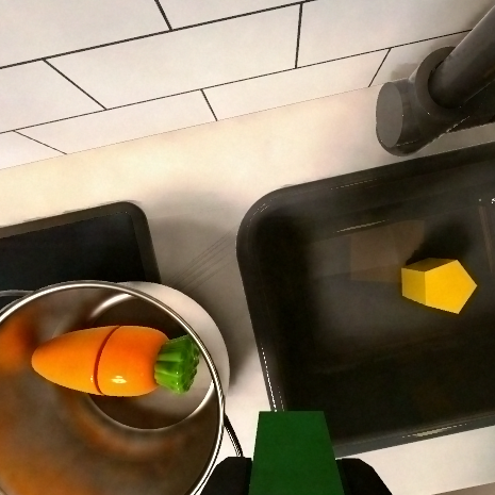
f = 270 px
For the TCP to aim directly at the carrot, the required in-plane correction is 3 inches to the left and 1 inch up.
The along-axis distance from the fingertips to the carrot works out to 2 inches.
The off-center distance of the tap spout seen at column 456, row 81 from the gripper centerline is 3 inches to the right.
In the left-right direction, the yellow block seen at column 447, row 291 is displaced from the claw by 5 inches to the right.
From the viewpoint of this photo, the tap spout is 4 inches away.
